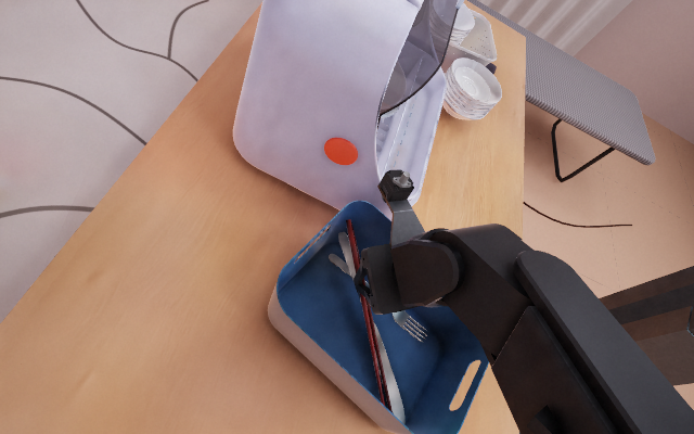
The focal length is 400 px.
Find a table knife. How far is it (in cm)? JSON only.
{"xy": [392, 381], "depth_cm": 49.1}
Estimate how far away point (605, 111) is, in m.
1.944
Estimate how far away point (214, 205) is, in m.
0.525
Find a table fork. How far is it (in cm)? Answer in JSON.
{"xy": [403, 318], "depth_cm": 55.0}
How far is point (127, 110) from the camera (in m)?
0.647
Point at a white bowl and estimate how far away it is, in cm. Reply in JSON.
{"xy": [470, 63], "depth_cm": 79.1}
